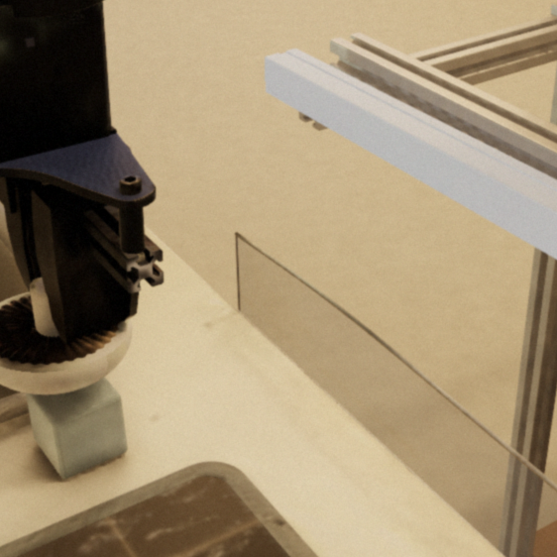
At what distance from the camera does the point at (460, 370) appear, in metres? Reply in plain English.
=> 1.25 meters from the camera.
Calculate the distance from the point at (493, 245) to the point at (175, 105). [metres] Reply in plain English.
=> Straight line: 0.67 meters.
If I drew a straight line from the point at (62, 520) to the point at (506, 423), how long would it be, in metres? Reply in plain English.
=> My estimate is 0.91 meters.
How much farther off is the point at (269, 20) than the point at (506, 423), in metres? Reply in plain English.
=> 1.07 meters behind.
What distance is the point at (62, 520) from the camera at, in metres? Reply in plain English.
=> 0.32 meters, roughly.
